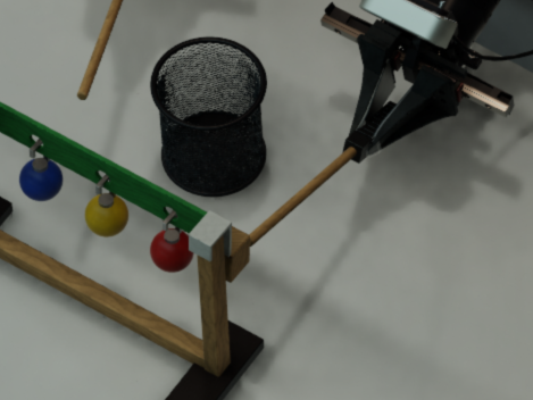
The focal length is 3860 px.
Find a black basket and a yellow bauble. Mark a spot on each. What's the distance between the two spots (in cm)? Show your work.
Black basket: pixel (201, 164), depth ≈ 305.7 cm
Yellow bauble: pixel (101, 209), depth ≈ 296.0 cm
Gap across the image ≈ 8.0 cm
Depth gap = 305.7 − 296.0 = 9.7 cm
Total distance = √(gap across the image² + depth gap²) = √(8.0² + 9.7²) = 12.6 cm
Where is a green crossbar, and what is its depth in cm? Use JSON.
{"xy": [13, 126], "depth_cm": 295.7}
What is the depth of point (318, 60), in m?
3.17
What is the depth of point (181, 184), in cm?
309.2
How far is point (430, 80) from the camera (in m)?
3.02
